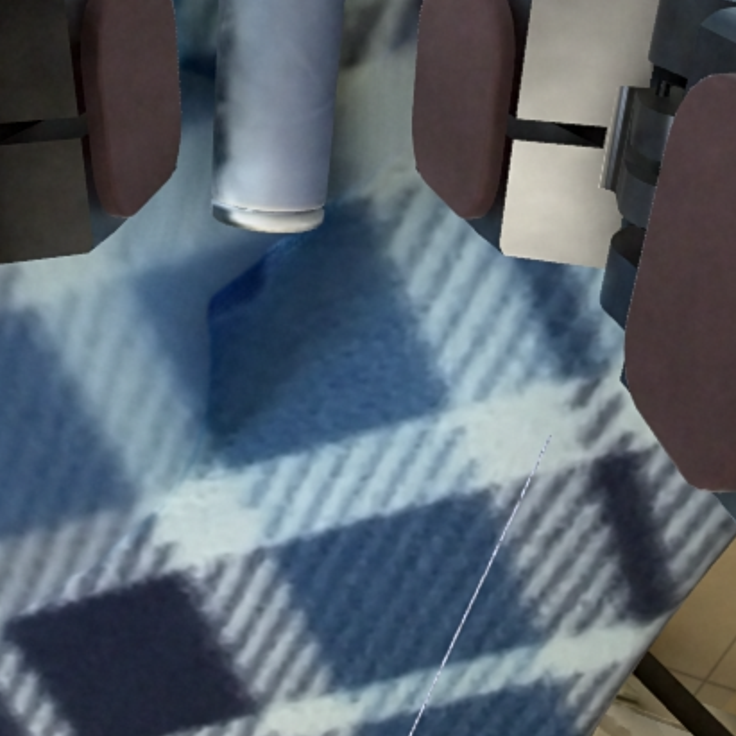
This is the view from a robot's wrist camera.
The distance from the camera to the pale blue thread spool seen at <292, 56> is 14.1 cm.
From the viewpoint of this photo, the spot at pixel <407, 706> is 22.2 cm away.
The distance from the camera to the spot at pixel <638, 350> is 8.1 cm.
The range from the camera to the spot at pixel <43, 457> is 18.7 cm.
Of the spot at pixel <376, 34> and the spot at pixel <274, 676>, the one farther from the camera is the spot at pixel <274, 676>.
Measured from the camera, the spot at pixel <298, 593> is 20.6 cm away.
